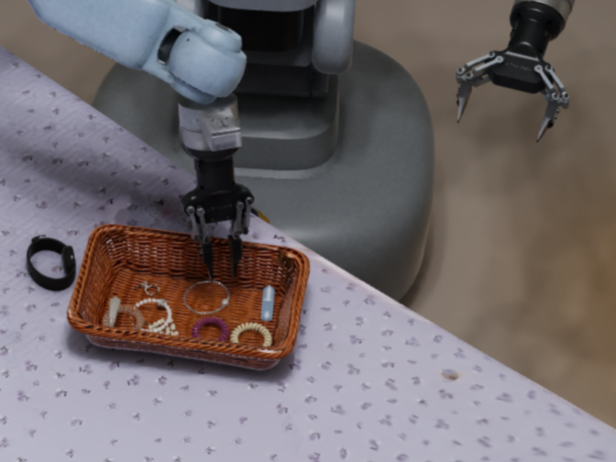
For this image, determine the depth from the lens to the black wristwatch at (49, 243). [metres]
3.02 meters

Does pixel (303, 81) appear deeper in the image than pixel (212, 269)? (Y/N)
Y

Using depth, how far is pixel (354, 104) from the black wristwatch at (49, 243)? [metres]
0.74 meters

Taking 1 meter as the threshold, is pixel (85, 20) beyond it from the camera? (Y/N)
Y

